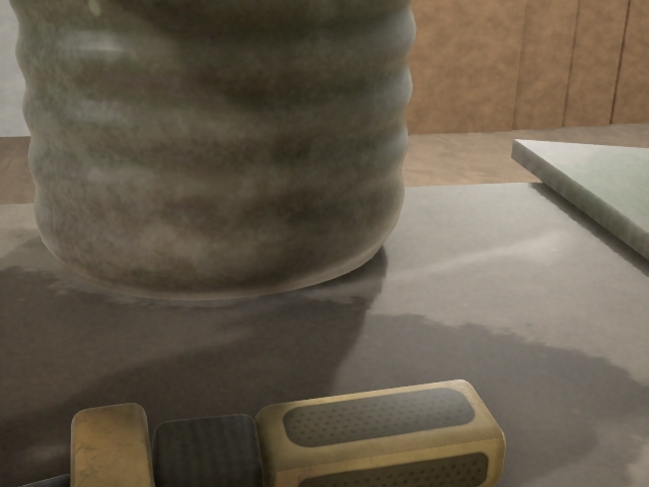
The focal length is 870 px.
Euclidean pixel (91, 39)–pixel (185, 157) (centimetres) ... 4.8
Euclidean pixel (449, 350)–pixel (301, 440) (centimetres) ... 9.6
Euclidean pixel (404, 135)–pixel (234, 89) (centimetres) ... 8.9
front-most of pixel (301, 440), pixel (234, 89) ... pixel (301, 440)
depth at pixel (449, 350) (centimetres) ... 29.2
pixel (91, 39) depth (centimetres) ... 27.9
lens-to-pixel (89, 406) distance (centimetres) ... 25.6
